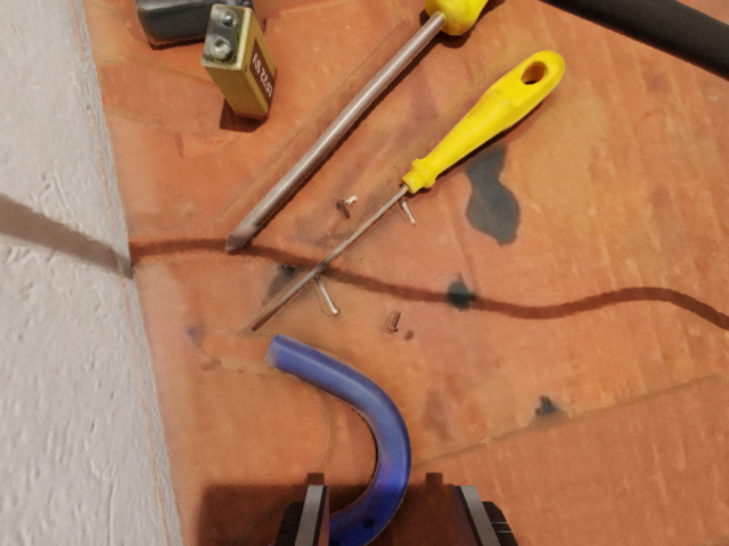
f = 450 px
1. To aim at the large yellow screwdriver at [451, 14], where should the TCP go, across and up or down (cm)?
right: 2.8 and up: 19.0
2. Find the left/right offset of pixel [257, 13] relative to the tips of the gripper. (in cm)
left: 6.0
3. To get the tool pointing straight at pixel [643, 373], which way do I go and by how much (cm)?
right: 11.6 and up: 3.3
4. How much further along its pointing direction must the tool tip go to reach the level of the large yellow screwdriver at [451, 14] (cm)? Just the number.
6.6
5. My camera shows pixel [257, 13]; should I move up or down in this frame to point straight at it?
up
